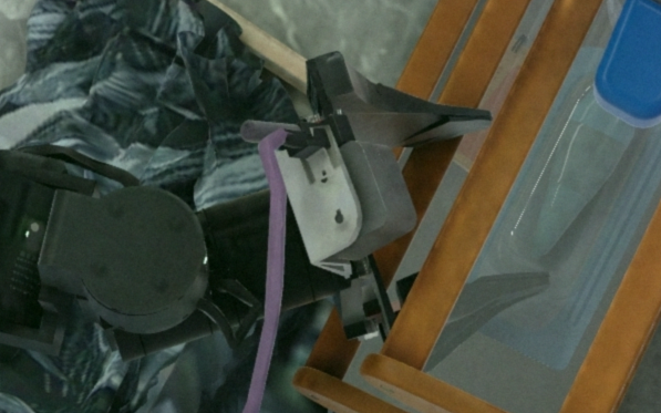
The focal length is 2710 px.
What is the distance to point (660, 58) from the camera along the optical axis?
1177mm

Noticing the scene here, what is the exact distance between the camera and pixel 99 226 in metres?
1.162

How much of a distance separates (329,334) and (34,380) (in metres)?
0.195

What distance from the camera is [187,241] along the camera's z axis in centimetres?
116.0

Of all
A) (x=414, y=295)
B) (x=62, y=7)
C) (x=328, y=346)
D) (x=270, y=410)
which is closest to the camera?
(x=414, y=295)

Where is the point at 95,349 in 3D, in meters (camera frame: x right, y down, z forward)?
(-0.125, 0.076, 1.446)

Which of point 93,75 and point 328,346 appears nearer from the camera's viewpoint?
point 328,346

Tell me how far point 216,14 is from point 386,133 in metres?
0.222

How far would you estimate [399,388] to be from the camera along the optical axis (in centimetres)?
115.4

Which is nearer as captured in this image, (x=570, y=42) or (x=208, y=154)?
(x=570, y=42)

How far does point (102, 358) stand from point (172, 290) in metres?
0.291

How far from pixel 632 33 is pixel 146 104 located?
0.388 meters

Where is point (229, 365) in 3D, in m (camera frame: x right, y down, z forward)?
(-0.052, 0.082, 1.388)

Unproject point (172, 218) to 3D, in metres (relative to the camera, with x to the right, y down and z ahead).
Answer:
(-0.068, 0.005, 1.163)

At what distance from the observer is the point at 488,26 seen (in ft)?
4.413

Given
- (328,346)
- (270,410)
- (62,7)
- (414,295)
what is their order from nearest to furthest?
(414,295), (328,346), (270,410), (62,7)

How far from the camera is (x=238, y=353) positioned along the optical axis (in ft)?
4.559

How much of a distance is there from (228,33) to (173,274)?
337 millimetres

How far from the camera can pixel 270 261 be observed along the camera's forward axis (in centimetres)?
110.1

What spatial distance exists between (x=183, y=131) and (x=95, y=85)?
0.055 m

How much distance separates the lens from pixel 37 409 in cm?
140.5

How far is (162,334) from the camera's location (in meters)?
1.236

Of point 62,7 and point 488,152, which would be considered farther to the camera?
point 62,7
